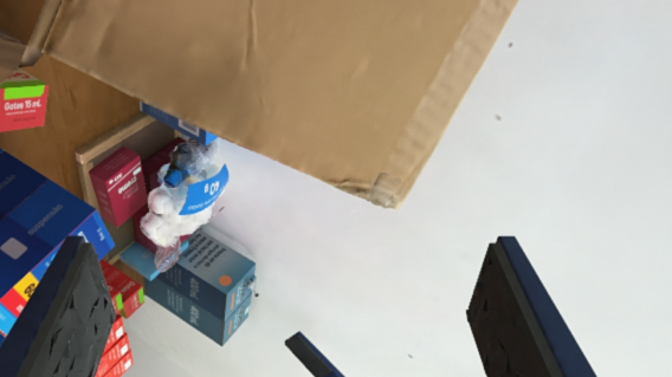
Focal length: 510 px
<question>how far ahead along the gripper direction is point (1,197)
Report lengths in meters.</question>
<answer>0.228 m</answer>
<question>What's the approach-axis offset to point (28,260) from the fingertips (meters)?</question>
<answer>0.177 m</answer>
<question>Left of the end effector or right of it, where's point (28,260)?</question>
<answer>left</answer>
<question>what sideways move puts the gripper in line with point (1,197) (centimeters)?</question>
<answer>left 22.3 cm</answer>
